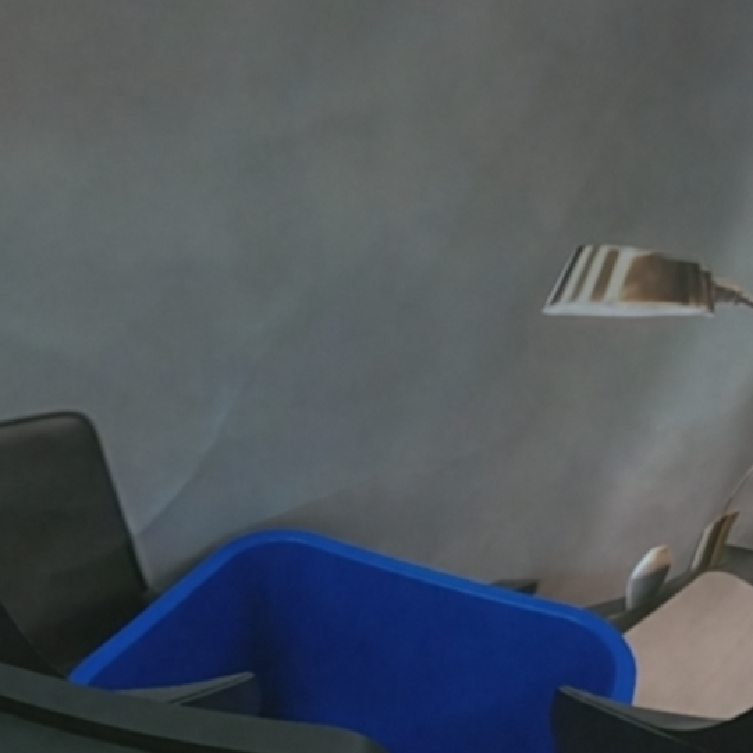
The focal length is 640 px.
### How far should the end effector advance along its axis to be level with pixel (x=369, y=677)? (Unit: meters)
0.176

### What depth does the camera see pixel (x=504, y=752) at? (Unit: meters)
0.342

### Which way is pixel (x=482, y=728), left or right of the gripper jaws?
right

### What planar nudge makes the fingers point straight at pixel (x=504, y=752)? (Unit: meters) Use signs: + is right and up.
(0.062, -0.228)

### Based on the hand-eye camera, up or down to aim at pixel (x=482, y=728)?
down

### does the gripper need to shift left to line up with pixel (x=369, y=677)
Yes or no?
yes

### how far forward must the claw go to be level with pixel (x=482, y=728)
(Unit: meters)
0.146

